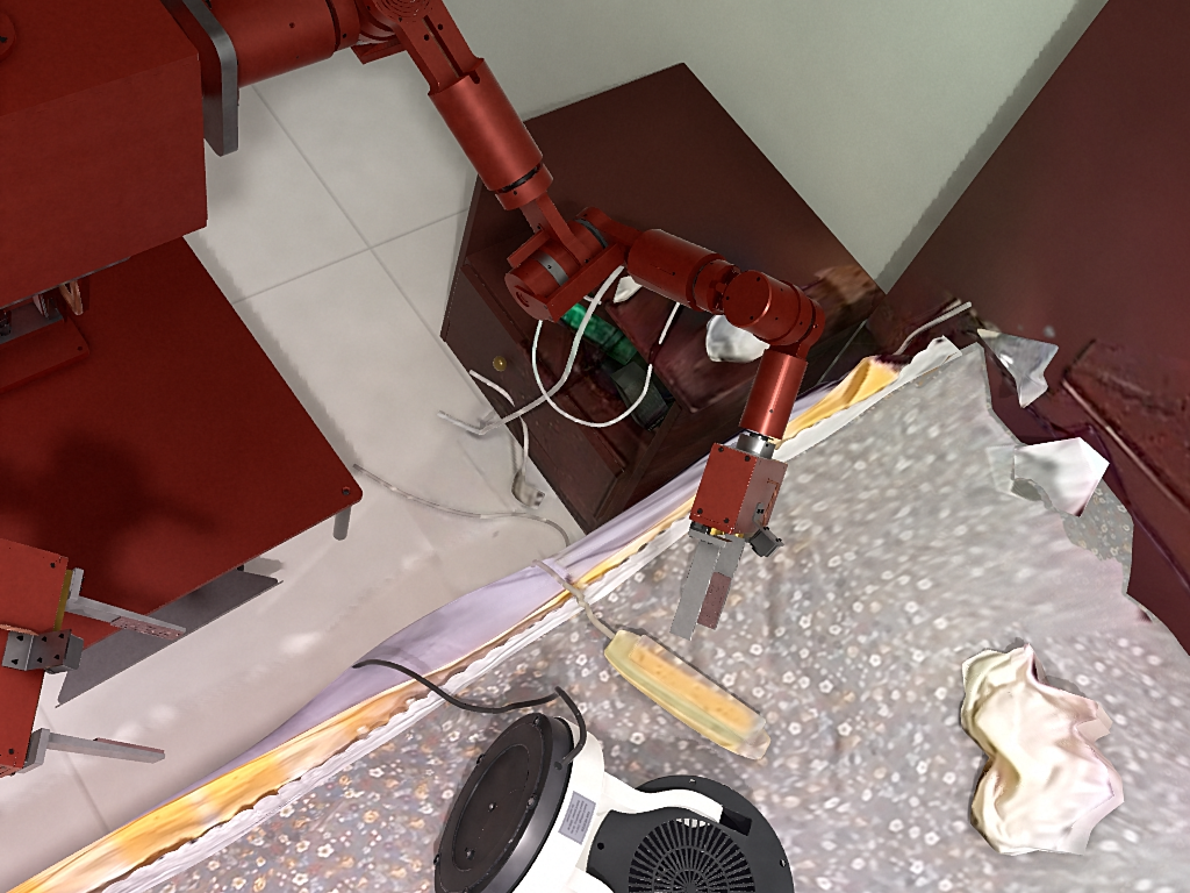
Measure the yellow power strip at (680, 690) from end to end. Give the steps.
Real span ≈ 19.9 cm
Opposite edges: (611, 641), (765, 750)
Span in the image = √((765 − 611)² + (750 − 641)²) = 189 px
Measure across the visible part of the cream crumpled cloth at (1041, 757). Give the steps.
Real span ≈ 20.2 cm
Opposite edges: (1031, 647), (1051, 852)
Span in the image = √((1051 − 1031)² + (852 − 647)²) = 206 px
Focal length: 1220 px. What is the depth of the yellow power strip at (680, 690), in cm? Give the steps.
Distance from the camera = focal length × real span / span in the image = 1220 × 19.9 / 189 = 128.5 cm
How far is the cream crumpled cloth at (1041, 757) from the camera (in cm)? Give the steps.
Distance from the camera = focal length × real span / span in the image = 1220 × 20.2 / 206 = 119.6 cm
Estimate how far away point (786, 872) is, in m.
1.136
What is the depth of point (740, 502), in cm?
109.2
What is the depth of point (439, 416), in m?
1.972
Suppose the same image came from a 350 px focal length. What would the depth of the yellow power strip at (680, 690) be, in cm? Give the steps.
Distance from the camera = focal length × real span / span in the image = 350 × 19.9 / 189 = 36.9 cm
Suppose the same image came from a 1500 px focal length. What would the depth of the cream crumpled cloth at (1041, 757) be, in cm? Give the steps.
Distance from the camera = focal length × real span / span in the image = 1500 × 20.2 / 206 = 147.1 cm
